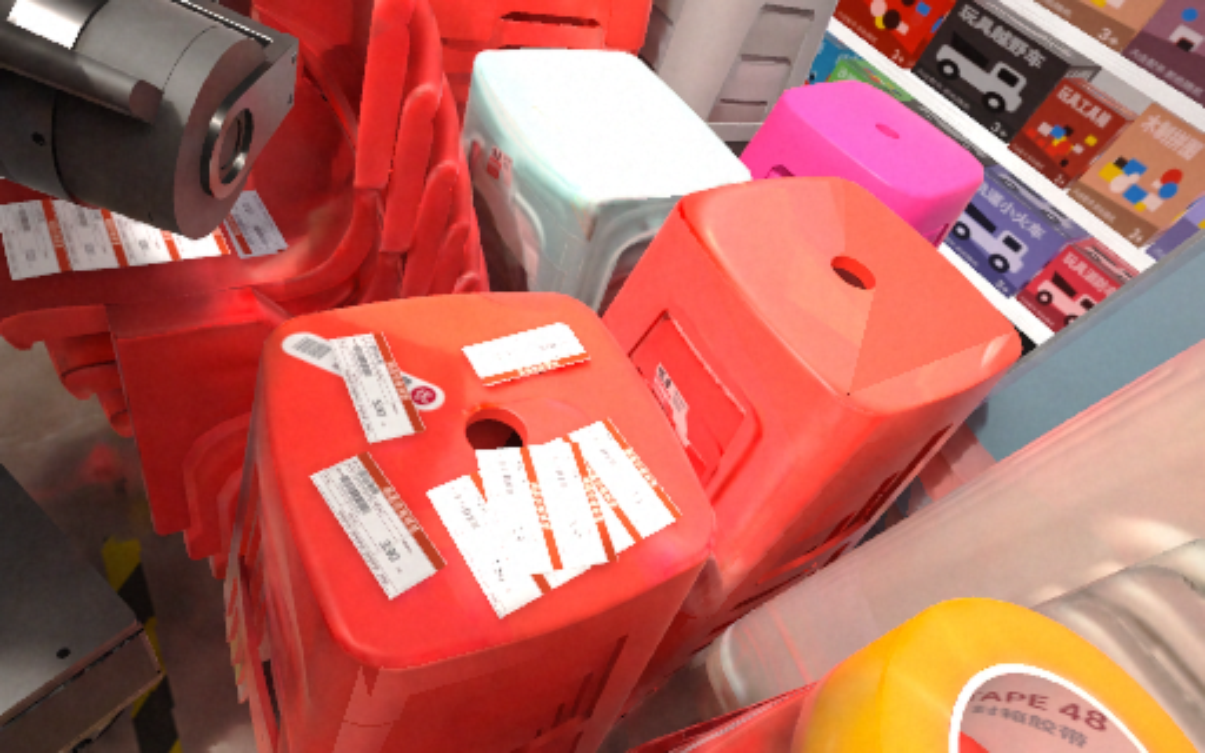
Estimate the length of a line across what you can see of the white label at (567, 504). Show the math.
Actual size ~ 3.6 cm
Opposite edges: (548, 510), (597, 496)
Apparent size = sqrt((597 - 548)**2 + (510 - 496)**2) = 51 px
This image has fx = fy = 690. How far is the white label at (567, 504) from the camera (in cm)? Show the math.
Depth = focal length * actual size / apparent size = 690 * 3.6 / 51 = 48.7 cm
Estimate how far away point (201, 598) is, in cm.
108.6
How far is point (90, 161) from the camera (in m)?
0.221
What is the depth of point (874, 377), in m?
0.538
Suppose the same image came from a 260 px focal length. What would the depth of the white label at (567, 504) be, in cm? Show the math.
Depth = focal length * actual size / apparent size = 260 * 3.6 / 51 = 18.4 cm
